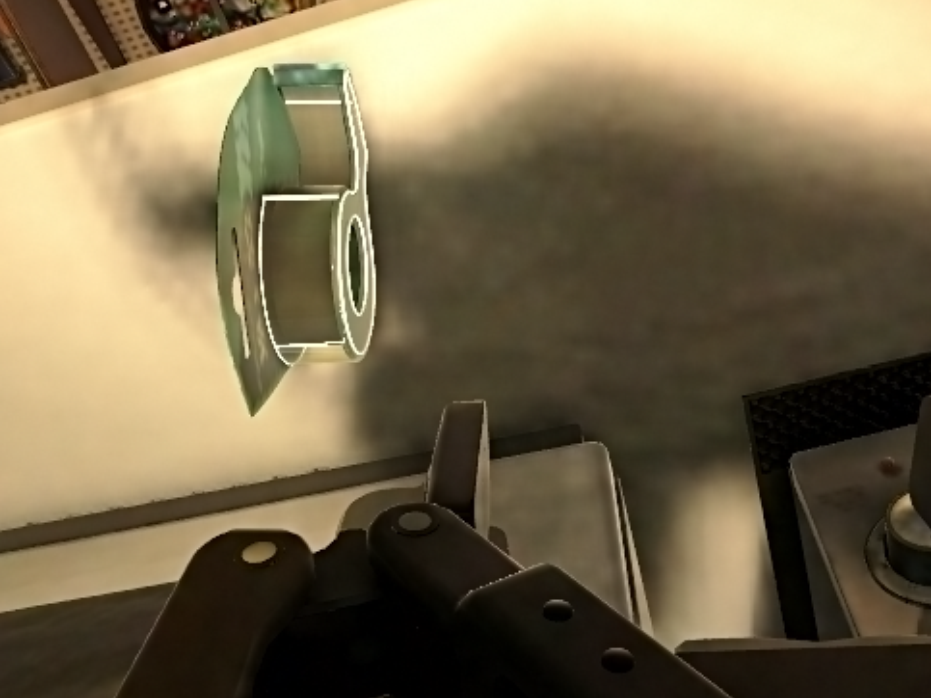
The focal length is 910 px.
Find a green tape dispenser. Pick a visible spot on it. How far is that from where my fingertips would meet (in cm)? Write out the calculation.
Where the fingertips would meet: at (689, 424), depth ≈ 17.1 cm
Green tape dispenser: at (319, 253), depth ≈ 26.4 cm
Ahead = object depth − fingertip depth = 26.4 − 17.1 = 9.3 cm
Right of the fingertips ≈ -9.1 cm
Down from the fingertips ≈ -4.0 cm
Distance = √(ahead² + right² + down²) = √(9.3² + (-9.1)² + (-4.0)²) = 13.6 cm
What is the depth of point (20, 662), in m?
0.321
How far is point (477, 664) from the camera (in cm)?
9.4
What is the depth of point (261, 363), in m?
0.258
